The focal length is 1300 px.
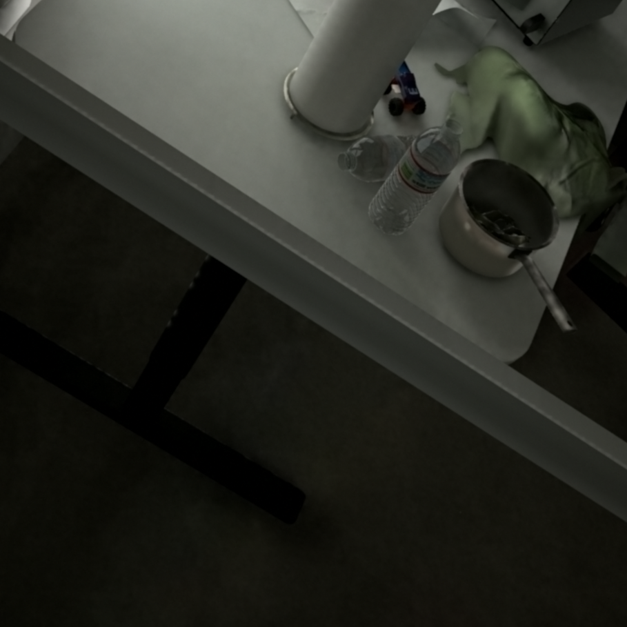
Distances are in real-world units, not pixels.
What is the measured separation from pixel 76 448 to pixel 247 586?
377mm

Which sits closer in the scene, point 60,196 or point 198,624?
point 198,624

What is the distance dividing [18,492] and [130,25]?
2.690ft

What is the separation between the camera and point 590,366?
2855 mm

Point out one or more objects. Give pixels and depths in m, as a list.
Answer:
- toy truck (410,98): 1.866 m
- paper towel roll (385,16): 1.625 m
- water bottle (422,158): 1.634 m
- metal saucepan (468,240): 1.735 m
- paper towel holder (316,131): 1.783 m
- green cloth (576,178): 1.932 m

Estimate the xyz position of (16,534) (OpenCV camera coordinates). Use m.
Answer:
(-0.483, 0.359, 2.106)

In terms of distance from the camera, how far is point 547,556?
251.6 cm

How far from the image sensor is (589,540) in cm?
258.1

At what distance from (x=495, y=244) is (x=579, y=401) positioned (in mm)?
1151

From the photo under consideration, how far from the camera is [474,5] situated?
2.121 m

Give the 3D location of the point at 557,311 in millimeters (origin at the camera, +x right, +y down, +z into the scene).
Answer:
(309, -3, 1645)

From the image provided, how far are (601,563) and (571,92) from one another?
981mm

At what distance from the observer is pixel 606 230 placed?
76.38 inches

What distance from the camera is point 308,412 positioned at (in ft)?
8.130

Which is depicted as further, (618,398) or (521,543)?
(618,398)

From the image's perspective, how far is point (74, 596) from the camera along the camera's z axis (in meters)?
2.087

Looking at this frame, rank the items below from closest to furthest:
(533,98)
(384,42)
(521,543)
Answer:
(384,42), (533,98), (521,543)

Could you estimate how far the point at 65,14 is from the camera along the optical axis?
1.734m
